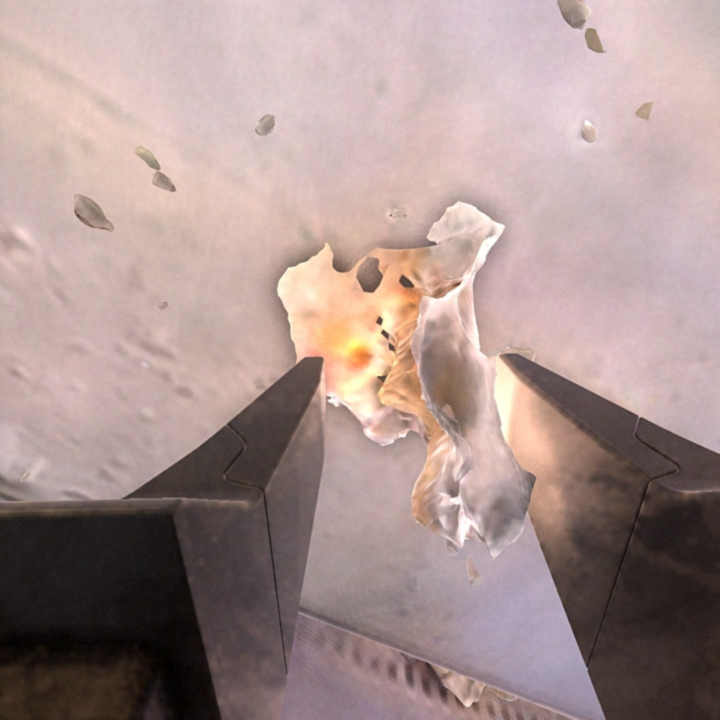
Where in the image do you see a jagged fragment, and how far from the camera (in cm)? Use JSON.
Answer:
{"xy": [446, 408], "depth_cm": 8.6}

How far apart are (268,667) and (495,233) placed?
87mm

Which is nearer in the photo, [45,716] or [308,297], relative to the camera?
[45,716]

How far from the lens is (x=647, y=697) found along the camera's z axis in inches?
2.64

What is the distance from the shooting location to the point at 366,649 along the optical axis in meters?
0.438

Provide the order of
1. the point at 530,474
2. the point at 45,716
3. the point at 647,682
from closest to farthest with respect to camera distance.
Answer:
the point at 45,716 → the point at 647,682 → the point at 530,474

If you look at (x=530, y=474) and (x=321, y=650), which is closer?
(x=530, y=474)

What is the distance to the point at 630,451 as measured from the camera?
70 mm

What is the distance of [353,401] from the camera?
0.424ft

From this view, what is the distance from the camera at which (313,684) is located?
39.0 centimetres

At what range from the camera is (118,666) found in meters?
0.044

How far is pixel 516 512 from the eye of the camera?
0.277 feet

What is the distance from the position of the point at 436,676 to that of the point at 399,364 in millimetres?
414

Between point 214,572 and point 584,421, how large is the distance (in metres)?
0.056

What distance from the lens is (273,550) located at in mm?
69

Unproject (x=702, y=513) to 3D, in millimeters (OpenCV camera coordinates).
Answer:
(35, 16, 55)

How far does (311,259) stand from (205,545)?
83 millimetres

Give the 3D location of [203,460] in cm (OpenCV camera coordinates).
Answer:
(-2.0, 1.3, 6.9)
